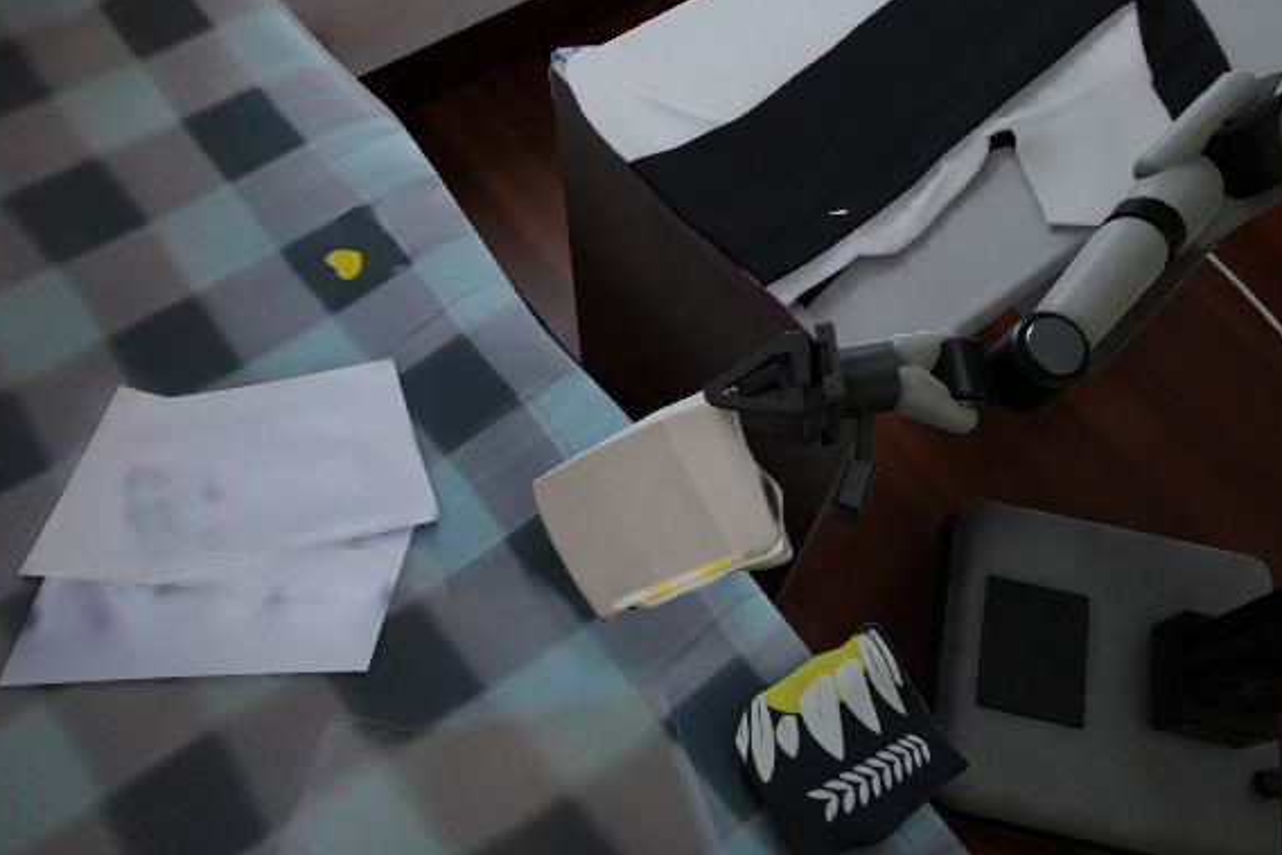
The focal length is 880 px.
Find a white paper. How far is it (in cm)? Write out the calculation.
Pixel: (371, 565)
Endpoints: (14, 651), (389, 597)
Apparent span = √((389 − 14)² + (651 − 597)²) = 379 px
Actual span ≈ 33.3 cm
Depth = focal length × actual span ÷ apparent span = 880 × 33.3 ÷ 379 = 77.3 cm
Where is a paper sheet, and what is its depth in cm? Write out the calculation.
Pixel: (310, 434)
Endpoints: (126, 494), (414, 435)
Apparent span = √((414 − 126)² + (494 − 435)²) = 294 px
Actual span ≈ 28.3 cm
Depth = focal length × actual span ÷ apparent span = 880 × 28.3 ÷ 294 = 84.7 cm
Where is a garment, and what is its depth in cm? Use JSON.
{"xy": [1007, 21], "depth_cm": 96.4}
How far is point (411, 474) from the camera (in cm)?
84.3
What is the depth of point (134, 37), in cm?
105.8
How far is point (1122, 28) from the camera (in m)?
0.97
